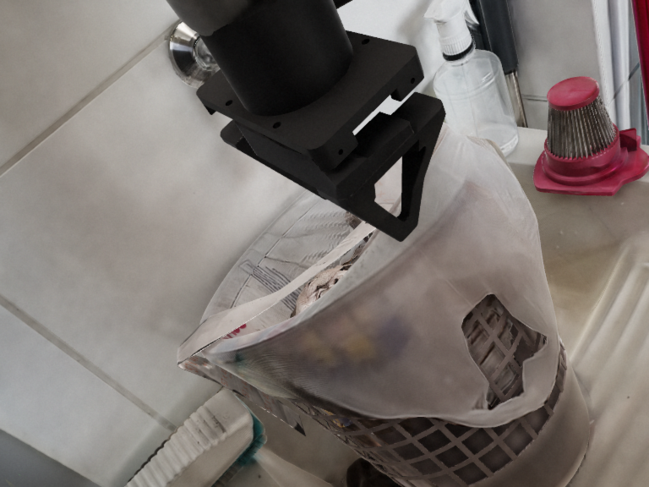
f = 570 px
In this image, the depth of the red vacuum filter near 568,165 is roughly 59.2 centimetres.
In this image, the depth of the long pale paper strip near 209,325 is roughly 44.4 centimetres.
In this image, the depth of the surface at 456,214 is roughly 38.1 centimetres.
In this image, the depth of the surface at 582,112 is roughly 55.7 centimetres.
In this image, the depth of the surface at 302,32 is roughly 22.2 centimetres.
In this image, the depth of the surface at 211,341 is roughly 41.9 centimetres.
